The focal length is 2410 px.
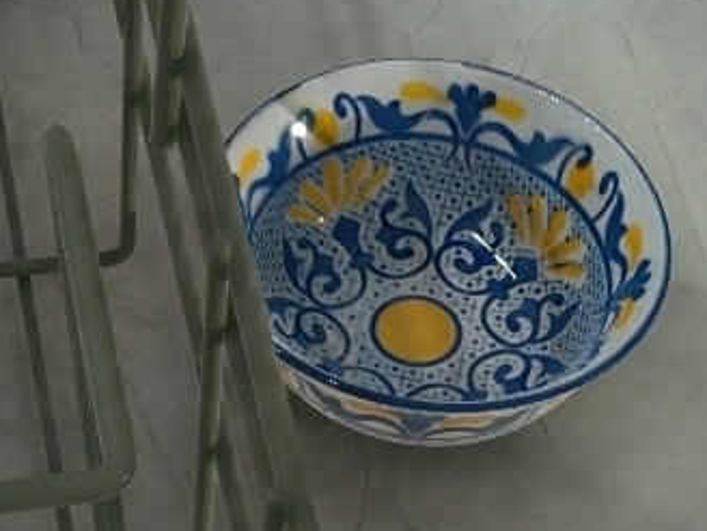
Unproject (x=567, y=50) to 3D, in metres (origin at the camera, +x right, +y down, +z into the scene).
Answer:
(0.067, -0.067, 0.750)

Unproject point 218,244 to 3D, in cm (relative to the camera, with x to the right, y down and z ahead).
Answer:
(-2.6, -0.4, 47.2)

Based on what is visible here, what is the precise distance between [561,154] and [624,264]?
4.0 cm

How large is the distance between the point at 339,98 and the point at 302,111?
0.038 feet

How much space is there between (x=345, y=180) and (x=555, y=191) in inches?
2.28

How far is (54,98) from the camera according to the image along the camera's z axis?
28.34 inches

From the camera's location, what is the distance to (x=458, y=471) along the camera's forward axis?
64.1 cm

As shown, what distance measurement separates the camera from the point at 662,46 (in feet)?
2.474

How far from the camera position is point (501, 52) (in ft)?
2.450

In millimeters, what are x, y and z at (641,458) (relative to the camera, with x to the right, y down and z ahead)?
(78, 52, 648)

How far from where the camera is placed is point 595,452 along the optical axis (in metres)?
0.649

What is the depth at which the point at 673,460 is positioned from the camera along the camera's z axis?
0.648 metres

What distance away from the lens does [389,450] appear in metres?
0.644

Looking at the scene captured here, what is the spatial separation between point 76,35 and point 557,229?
0.170m

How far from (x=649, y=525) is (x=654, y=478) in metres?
0.016

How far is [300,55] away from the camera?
2.426ft

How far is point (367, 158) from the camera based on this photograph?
667 mm
